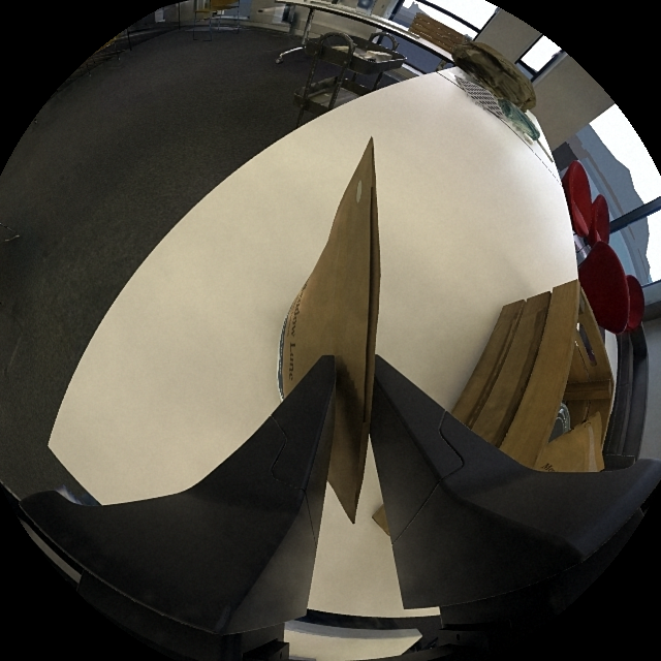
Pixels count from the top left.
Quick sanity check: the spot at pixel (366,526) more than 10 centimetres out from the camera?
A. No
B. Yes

B

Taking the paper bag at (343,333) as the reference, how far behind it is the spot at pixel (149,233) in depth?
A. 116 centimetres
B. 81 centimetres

B

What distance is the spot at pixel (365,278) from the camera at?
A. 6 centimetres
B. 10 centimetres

A

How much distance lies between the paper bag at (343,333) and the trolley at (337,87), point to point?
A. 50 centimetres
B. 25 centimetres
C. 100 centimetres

C

